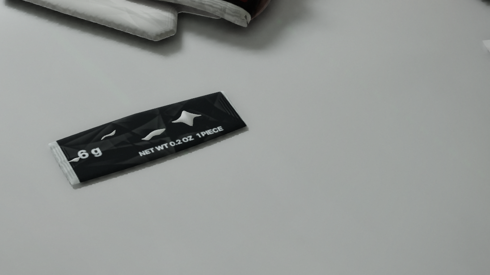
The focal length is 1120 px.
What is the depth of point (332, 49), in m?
0.725
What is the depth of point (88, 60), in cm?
71.2
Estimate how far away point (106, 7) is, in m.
0.739
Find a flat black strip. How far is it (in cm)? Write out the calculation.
Pixel: (150, 145)
Endpoints: (59, 165), (235, 106)
Size in the image = sqrt((235 - 59)**2 + (165 - 106)**2) = 186 px
True size ~ 11.3 cm
Depth = focal length * true size / size in the image = 1120 * 11.3 / 186 = 68.0 cm
